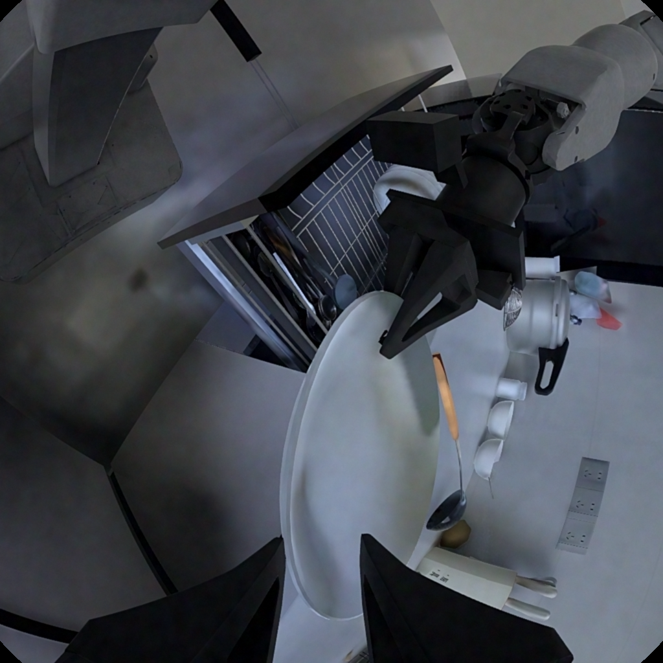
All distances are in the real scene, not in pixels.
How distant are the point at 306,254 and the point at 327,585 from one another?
0.51 metres

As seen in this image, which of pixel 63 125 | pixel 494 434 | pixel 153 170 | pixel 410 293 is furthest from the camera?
pixel 494 434

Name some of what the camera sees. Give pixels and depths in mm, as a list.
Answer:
- kitchen drawer (329, 160): 293 mm
- ladle (443, 513): 529 mm

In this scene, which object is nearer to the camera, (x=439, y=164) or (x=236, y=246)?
(x=439, y=164)

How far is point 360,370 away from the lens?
19.7cm

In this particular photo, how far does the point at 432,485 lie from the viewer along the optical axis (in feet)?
0.78

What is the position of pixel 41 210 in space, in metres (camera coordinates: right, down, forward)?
(-0.578, -0.242, 0.396)

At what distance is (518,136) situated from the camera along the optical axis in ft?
0.56

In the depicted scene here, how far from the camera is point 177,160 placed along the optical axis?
23.85 inches

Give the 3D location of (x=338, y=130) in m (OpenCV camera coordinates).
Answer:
(0.010, -0.261, 0.348)

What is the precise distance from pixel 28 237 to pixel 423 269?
0.70 metres

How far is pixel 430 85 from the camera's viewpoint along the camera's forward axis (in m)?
0.47

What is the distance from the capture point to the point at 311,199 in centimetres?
66.3

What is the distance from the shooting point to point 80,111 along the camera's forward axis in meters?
0.24

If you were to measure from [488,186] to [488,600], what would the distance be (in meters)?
0.73

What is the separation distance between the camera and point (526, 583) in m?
0.44

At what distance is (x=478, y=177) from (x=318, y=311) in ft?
1.43

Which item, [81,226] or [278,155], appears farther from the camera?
[81,226]
